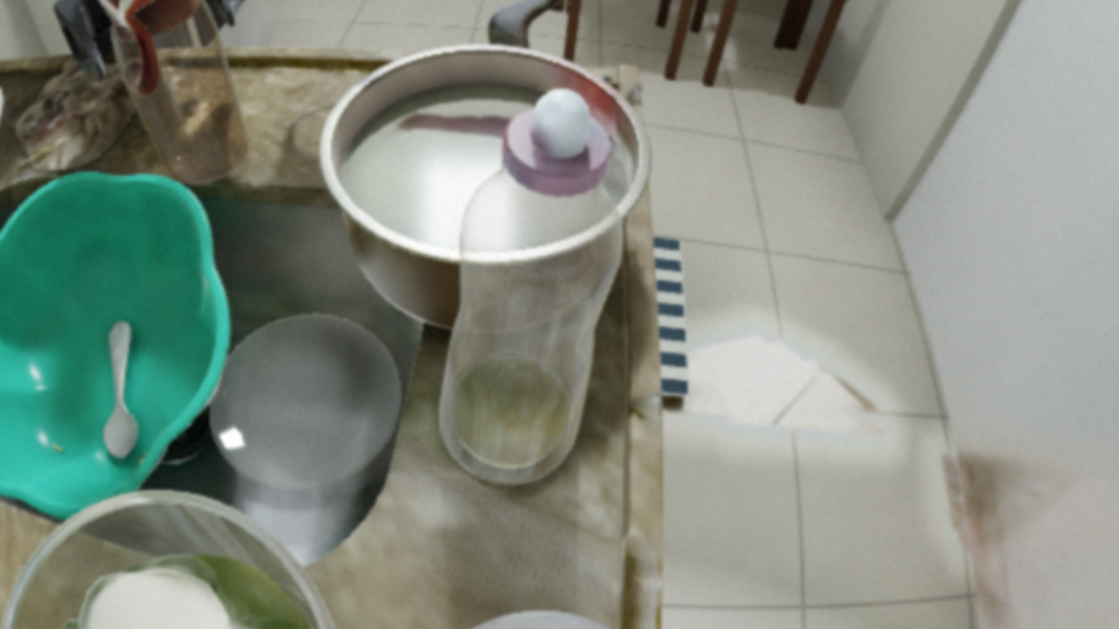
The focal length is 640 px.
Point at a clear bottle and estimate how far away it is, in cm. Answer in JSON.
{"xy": [496, 398], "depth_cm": 24.7}
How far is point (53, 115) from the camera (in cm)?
48.4
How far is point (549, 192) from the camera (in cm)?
16.7
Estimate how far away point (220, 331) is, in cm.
39.1
